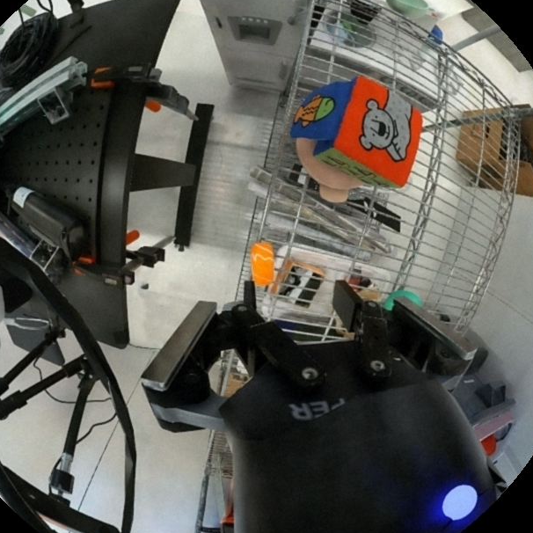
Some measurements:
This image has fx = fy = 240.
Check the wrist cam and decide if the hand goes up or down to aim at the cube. Up
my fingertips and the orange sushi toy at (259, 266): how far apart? 13.8 centimetres
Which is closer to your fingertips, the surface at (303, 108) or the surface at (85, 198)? The surface at (303, 108)
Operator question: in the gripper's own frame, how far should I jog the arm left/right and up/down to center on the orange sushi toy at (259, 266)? 2.0 centimetres left, then 2.9 centimetres down
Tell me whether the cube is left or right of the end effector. Right
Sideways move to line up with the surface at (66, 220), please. 26.8 centimetres left
